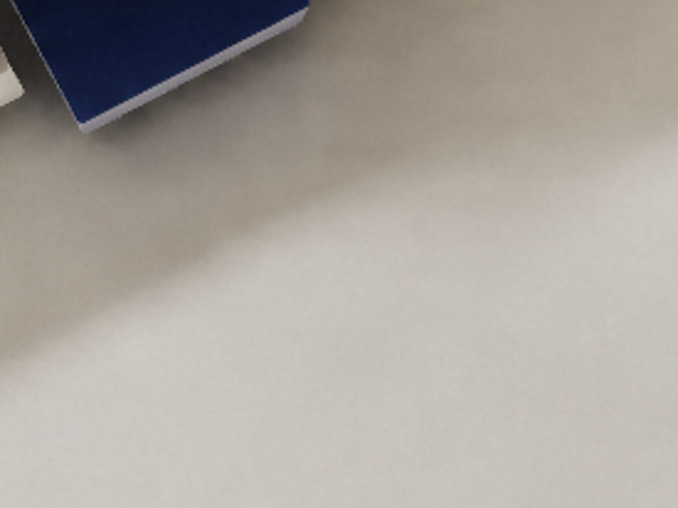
Depth estimate for pixel column 324, row 260, please.
26.9 centimeters

How far away does pixel column 531, row 442 sit from the point where this was shot?
27.3 centimeters

Please report the distance between the lens and pixel column 474, row 166.
27.3 centimeters

